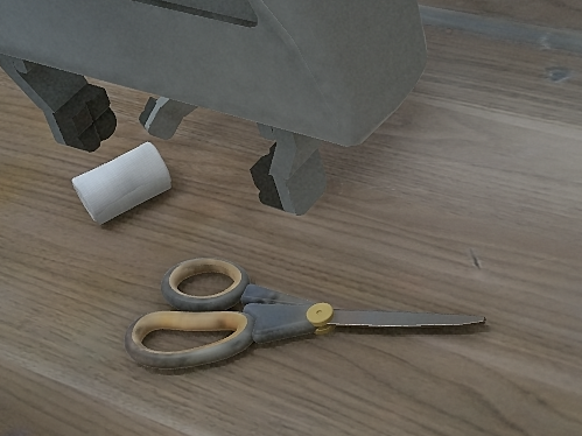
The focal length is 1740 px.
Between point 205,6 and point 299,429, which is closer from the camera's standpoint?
point 205,6

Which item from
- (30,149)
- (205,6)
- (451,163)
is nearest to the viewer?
(205,6)

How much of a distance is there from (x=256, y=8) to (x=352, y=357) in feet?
1.536

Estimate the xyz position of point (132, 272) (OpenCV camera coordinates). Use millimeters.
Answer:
(-93, 32, 1026)

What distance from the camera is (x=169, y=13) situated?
505mm

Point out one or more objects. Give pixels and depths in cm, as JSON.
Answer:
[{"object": "white cylinder", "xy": [142, 183], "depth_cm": 106.1}]

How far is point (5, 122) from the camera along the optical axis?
3.865 feet

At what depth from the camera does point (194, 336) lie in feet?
3.183

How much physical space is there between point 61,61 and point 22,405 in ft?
1.444

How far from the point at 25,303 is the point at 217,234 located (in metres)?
0.120

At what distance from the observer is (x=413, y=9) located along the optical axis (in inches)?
19.38

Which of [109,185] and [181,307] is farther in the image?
[109,185]

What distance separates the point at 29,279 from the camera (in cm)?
104.5

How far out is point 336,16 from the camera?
18.42 inches

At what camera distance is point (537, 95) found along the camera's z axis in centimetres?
105.7

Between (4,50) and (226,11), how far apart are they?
113 mm

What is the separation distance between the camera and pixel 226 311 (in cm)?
96.3

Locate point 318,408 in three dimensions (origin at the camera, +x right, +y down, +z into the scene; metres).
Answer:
(0.015, 0.099, 0.904)
